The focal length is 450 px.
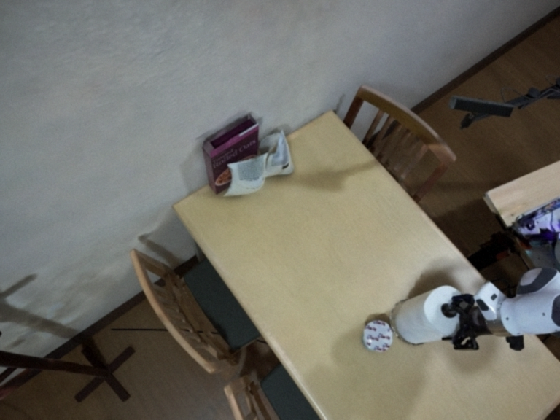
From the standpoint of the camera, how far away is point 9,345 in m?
1.64

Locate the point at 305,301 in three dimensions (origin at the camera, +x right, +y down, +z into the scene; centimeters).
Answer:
(8.8, 31.1, 151.4)

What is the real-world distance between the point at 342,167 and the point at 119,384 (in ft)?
4.60

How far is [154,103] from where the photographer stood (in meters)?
1.11

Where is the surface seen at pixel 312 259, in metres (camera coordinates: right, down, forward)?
(0.115, 0.174, 1.575)

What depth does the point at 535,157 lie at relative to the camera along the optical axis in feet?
8.99

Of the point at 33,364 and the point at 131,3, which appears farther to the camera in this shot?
the point at 33,364

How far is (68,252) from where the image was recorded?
140.3 centimetres

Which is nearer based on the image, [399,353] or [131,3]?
[131,3]

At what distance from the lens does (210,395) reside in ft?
6.82

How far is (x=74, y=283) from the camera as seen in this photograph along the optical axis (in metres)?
1.60

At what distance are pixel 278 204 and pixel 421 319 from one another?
64.6cm

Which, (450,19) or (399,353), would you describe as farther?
(450,19)

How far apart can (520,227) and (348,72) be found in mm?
884

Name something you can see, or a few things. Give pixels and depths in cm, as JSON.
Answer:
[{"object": "white plastic snack bag", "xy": [279, 161], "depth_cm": 158.2}, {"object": "chair", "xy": [221, 302], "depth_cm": 179.5}, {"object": "small cup", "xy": [379, 334], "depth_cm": 141.1}]

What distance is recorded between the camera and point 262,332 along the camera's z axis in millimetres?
1468

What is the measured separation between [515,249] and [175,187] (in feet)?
4.26

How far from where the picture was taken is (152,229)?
1.67 metres
